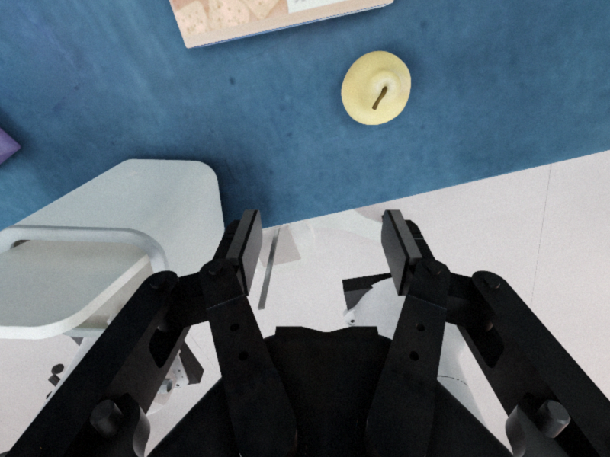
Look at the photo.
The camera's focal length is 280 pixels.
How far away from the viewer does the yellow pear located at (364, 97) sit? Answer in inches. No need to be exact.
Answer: 10 in.
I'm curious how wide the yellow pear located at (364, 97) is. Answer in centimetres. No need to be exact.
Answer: 7 cm.
